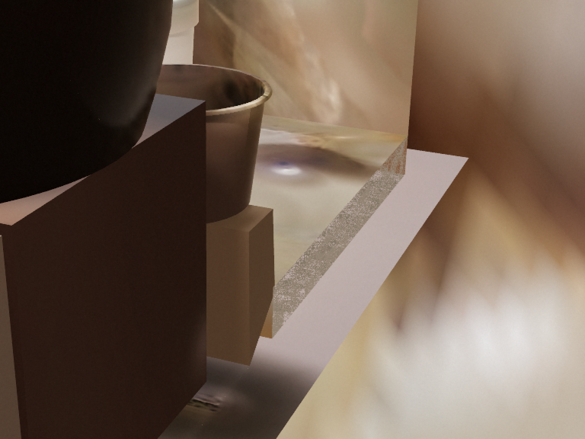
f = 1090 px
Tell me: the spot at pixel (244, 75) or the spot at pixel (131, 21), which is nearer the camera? The spot at pixel (131, 21).
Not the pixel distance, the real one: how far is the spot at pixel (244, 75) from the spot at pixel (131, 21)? 649 millimeters.
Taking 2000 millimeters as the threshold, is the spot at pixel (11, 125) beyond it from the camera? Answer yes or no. No.
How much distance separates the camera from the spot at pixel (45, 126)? 1075 millimeters.
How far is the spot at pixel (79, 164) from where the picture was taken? 1146 millimeters.
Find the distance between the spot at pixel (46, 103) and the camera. 1059 millimeters.
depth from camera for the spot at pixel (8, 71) 1013 millimeters.
